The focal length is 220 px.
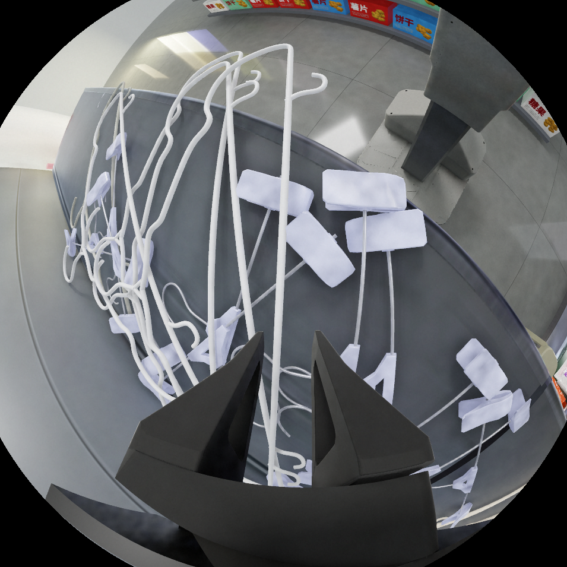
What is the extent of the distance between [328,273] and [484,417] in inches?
7.04

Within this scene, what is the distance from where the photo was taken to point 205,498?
2.6cm

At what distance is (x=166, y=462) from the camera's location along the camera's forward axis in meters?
0.03

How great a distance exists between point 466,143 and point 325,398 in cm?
105.1

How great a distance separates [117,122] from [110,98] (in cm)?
12.1

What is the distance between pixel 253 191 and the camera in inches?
5.48

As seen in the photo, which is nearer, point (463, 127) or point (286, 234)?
point (286, 234)

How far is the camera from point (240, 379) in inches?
2.54

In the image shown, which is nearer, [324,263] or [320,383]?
[320,383]

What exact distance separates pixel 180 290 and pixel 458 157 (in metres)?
1.06

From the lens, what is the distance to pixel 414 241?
4.16 inches

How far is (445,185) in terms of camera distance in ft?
2.44

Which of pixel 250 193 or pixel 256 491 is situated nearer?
pixel 256 491

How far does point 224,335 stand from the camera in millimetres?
165

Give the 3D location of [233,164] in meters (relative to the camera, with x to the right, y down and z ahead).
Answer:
(-0.036, -0.084, 0.138)

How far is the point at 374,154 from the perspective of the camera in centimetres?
83.4

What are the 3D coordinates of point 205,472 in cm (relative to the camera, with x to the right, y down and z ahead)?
(-1.7, 4.2, 3.4)

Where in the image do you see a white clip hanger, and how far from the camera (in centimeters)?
(406, 236), 10.8 centimeters
